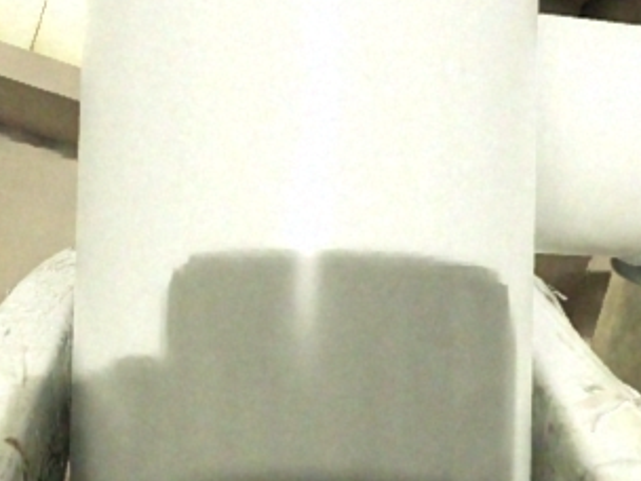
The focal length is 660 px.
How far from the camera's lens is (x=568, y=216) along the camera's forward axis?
0.110m

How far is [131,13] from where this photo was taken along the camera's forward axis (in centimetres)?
8.6

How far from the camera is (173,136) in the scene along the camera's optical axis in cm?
8.0

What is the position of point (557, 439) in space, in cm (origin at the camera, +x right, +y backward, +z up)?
(3.3, -9.3, -2.8)

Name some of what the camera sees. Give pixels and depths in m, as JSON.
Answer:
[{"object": "white hair dryer", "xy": [287, 165], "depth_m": 0.076}]

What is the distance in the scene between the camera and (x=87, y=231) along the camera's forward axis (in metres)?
0.089

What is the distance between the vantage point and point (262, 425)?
0.233 feet

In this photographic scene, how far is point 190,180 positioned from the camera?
0.078 m

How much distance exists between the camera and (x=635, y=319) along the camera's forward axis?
530mm

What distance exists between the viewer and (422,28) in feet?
0.268

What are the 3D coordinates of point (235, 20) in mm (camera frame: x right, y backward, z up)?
(-10, -79, 24)

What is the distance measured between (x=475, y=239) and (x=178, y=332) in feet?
0.121
